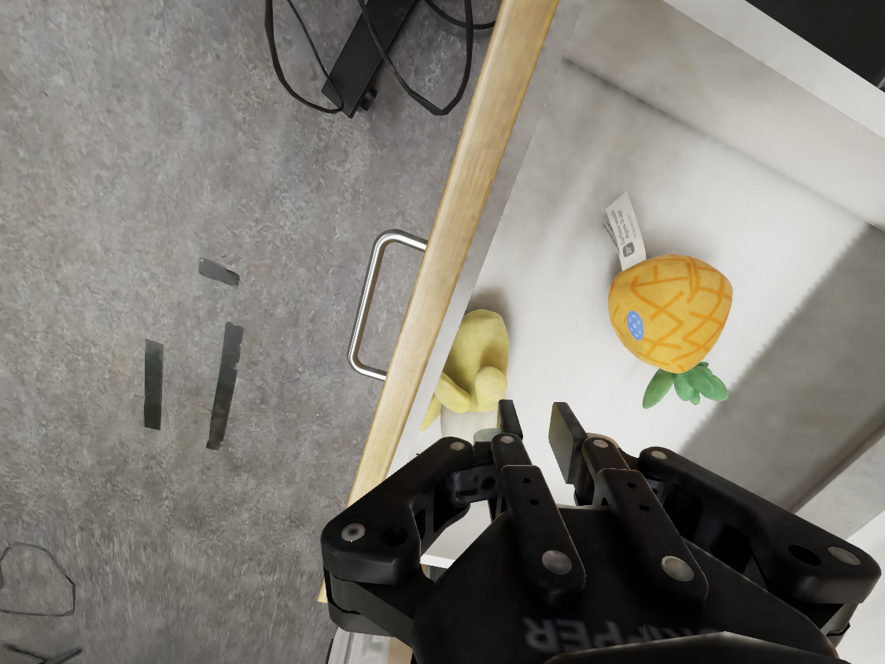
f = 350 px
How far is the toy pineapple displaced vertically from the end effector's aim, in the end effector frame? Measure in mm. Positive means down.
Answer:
-43
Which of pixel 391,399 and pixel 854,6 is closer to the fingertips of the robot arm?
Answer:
pixel 391,399
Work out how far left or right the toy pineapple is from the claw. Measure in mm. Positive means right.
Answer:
106
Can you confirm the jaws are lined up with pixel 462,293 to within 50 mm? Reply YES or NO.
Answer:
NO.
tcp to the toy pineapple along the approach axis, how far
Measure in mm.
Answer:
75
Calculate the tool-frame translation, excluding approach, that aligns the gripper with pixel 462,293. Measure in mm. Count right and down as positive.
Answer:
[-35, -55]
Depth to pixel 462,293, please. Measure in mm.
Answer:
199
